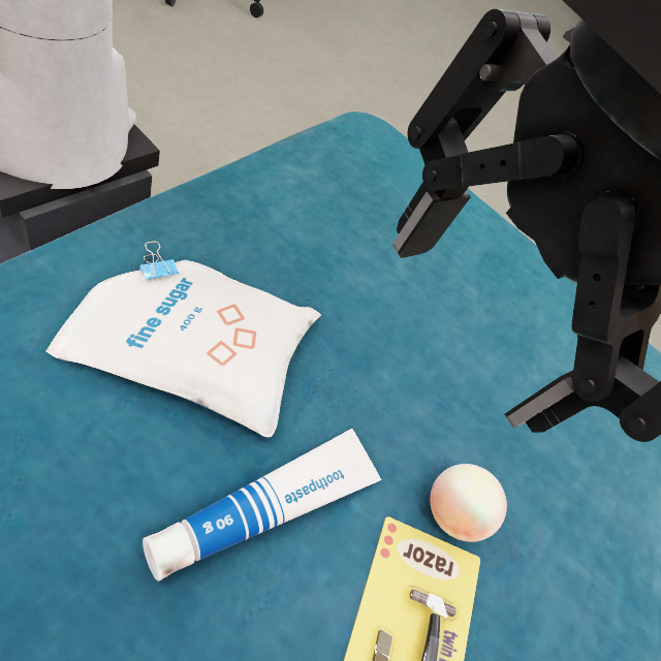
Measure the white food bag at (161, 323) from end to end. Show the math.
Physical span ≈ 19.0 cm
Endpoints: (86, 295), (286, 370)
Apparent span = √((286 − 86)² + (370 − 295)²) = 214 px
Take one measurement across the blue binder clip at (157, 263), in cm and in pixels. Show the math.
Physical span ≈ 3.6 cm
Endpoints: (153, 240), (160, 276)
Apparent span = √((160 − 153)² + (276 − 240)²) = 37 px
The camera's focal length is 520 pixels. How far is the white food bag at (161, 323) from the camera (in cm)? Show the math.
Depth = focal length × physical span ÷ apparent span = 520 × 19.0 ÷ 214 = 46.2 cm
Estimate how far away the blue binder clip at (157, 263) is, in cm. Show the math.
Depth = focal length × physical span ÷ apparent span = 520 × 3.6 ÷ 37 = 50.6 cm
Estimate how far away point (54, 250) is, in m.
0.476
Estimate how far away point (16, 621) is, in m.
0.328
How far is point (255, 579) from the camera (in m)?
0.388
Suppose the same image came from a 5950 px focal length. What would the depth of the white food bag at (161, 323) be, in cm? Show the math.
Depth = focal length × physical span ÷ apparent span = 5950 × 19.0 ÷ 214 = 528.3 cm
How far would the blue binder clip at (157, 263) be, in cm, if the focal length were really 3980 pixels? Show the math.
Depth = focal length × physical span ÷ apparent span = 3980 × 3.6 ÷ 37 = 387.2 cm
